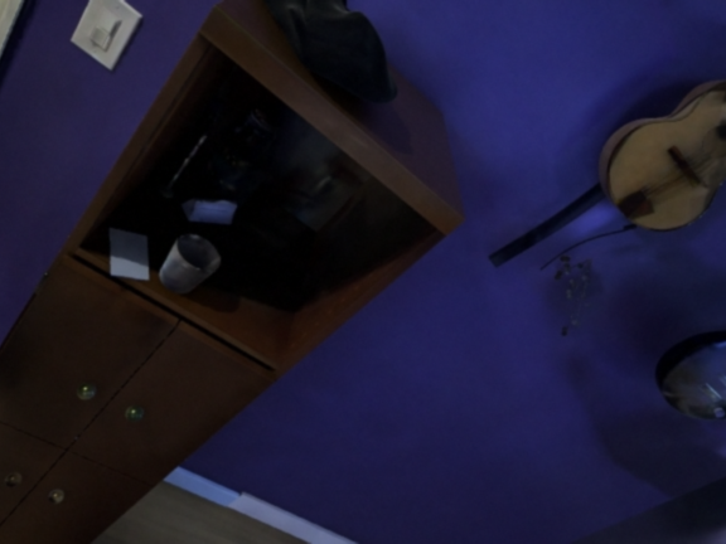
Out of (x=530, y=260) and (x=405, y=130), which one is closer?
(x=405, y=130)

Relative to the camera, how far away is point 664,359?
48.32 inches

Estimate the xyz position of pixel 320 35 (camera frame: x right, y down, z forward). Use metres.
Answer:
(-0.043, -0.243, 0.523)

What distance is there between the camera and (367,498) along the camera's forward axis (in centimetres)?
176.5

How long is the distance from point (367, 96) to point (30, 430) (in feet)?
2.657

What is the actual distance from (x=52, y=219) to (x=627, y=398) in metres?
1.537

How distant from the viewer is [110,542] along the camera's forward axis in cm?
150.7

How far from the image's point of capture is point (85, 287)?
70.2 cm

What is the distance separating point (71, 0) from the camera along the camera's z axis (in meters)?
0.890

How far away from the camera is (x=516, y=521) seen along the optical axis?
181.9 centimetres

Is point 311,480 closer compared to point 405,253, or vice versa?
point 405,253

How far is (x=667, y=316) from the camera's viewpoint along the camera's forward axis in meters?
1.230

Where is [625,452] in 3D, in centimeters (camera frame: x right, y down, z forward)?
(82.3, 56.6, 155.5)

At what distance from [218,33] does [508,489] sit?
166.2cm

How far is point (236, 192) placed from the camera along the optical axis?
0.924m

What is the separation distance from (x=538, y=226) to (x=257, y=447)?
1111 mm
